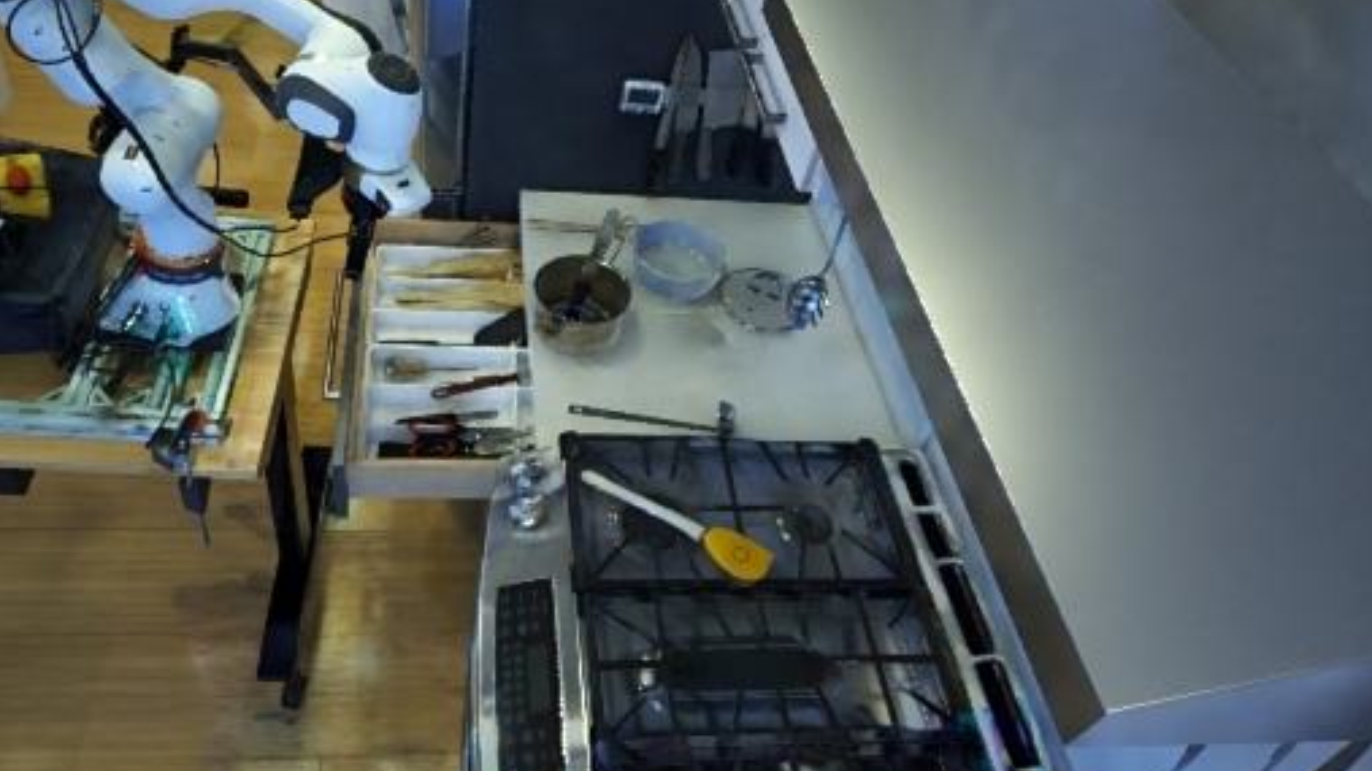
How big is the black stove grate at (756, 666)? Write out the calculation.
Real size ~ 50.8 cm
Edge pixels: (587, 672), (952, 660)
Size in pixels = sqrt((952 - 587)**2 + (672 - 660)**2) = 365 px
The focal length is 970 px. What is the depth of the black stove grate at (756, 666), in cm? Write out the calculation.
Distance from the camera = focal length * real size / size in pixels = 970 * 50.8 / 365 = 135.0 cm
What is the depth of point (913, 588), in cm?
140.7
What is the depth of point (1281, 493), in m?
0.496
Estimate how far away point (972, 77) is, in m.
0.772
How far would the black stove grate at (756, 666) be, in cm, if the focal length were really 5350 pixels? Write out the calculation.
Distance from the camera = focal length * real size / size in pixels = 5350 * 50.8 / 365 = 744.6 cm
